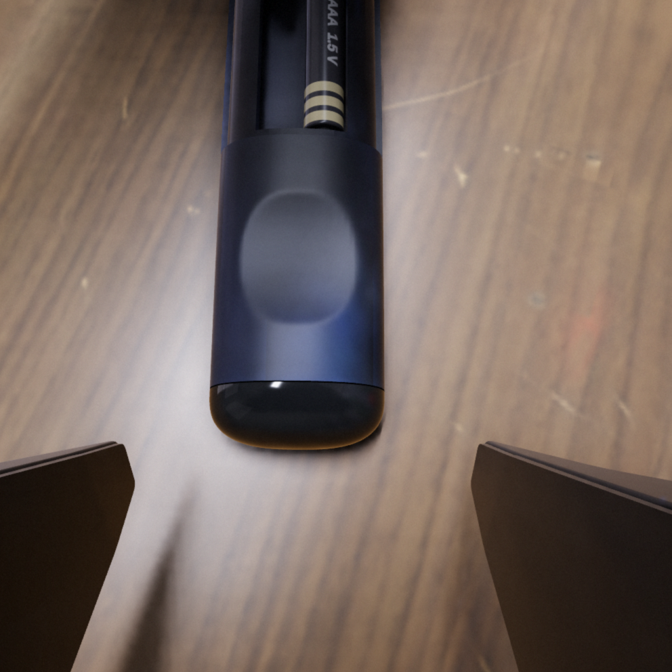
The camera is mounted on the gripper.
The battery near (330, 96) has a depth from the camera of 0.159 meters.
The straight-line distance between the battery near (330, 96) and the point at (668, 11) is 0.112 meters.
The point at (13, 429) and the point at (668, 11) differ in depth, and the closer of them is the point at (13, 429).
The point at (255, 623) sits 0.149 meters from the camera.
